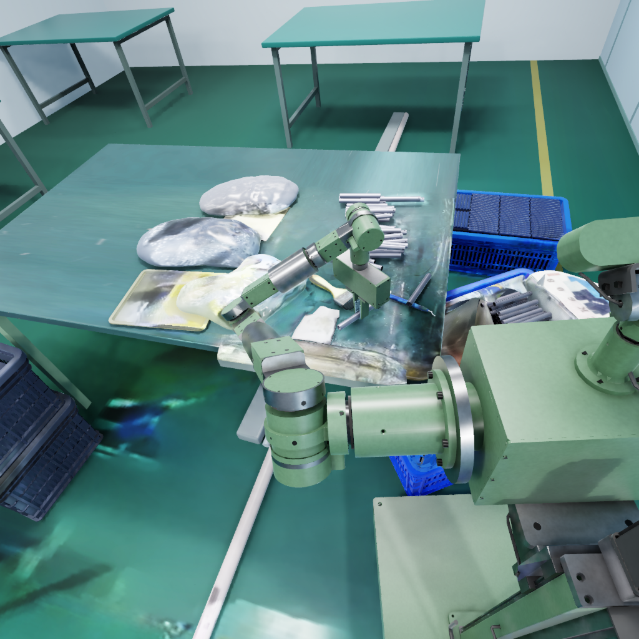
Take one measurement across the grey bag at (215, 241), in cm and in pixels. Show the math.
True size ≈ 39.8 cm
Opposite edges: (138, 241), (260, 242)
Size in pixels = √((260 - 138)² + (242 - 241)²) = 122 px
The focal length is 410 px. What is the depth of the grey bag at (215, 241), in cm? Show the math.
Depth = focal length × true size / size in pixels = 410 × 39.8 / 122 = 133.8 cm
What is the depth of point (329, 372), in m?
0.964
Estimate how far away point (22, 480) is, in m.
1.492
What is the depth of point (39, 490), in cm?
157.2
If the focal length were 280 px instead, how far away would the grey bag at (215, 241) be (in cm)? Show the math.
Depth = focal length × true size / size in pixels = 280 × 39.8 / 122 = 91.3 cm
